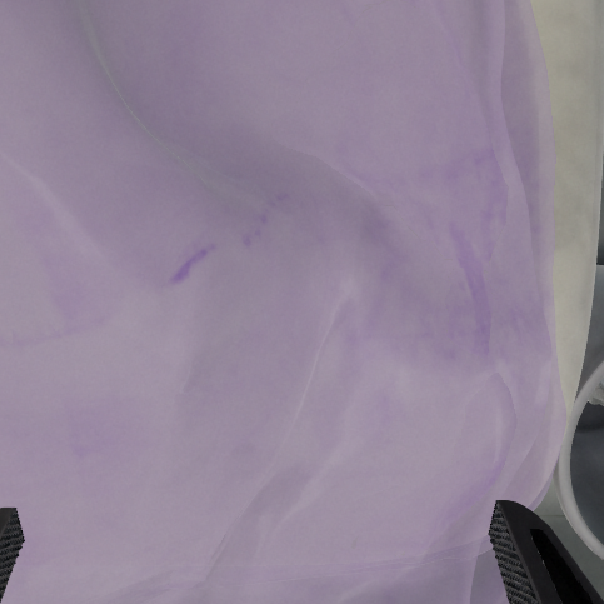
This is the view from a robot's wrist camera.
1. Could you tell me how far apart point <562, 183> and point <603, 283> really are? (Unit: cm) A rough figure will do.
41
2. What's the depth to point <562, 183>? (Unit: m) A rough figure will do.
0.23
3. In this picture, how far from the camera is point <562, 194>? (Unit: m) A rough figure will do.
0.24
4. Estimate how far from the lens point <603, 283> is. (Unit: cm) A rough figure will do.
60
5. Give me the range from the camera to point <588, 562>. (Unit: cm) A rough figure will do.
78
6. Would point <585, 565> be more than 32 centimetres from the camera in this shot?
yes
